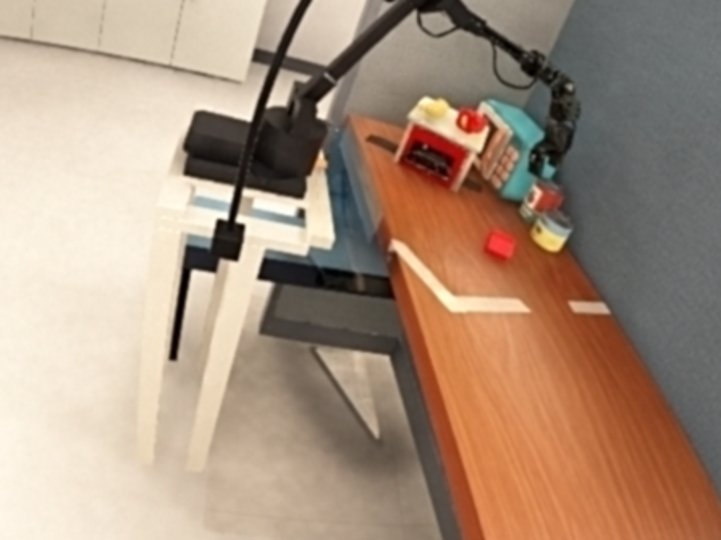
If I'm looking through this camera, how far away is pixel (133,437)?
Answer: 1159 mm
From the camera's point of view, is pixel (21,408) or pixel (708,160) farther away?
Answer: pixel (21,408)
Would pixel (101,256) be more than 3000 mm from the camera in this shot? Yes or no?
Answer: no
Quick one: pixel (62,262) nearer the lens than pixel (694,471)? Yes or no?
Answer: no
